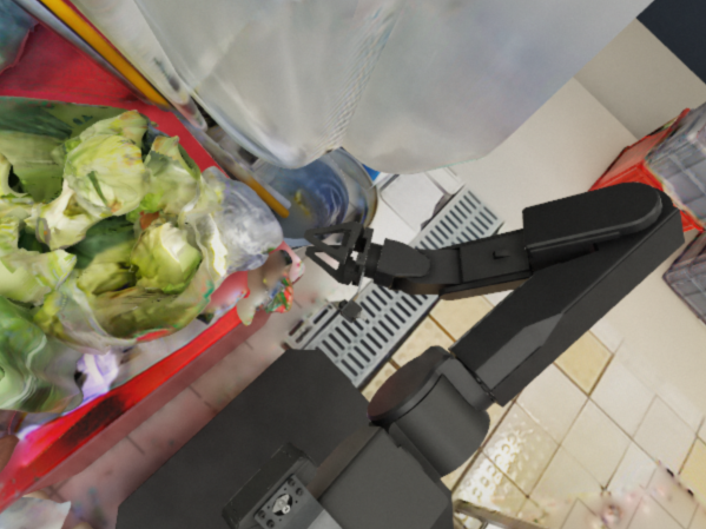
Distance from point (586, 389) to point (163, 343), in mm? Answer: 1460 mm.
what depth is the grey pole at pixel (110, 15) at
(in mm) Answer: 246 mm.
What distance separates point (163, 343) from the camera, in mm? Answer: 856 mm.
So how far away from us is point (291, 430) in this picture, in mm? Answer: 1166 mm.
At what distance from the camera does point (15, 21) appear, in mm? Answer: 894 mm.
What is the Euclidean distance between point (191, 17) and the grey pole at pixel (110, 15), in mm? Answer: 315 mm.
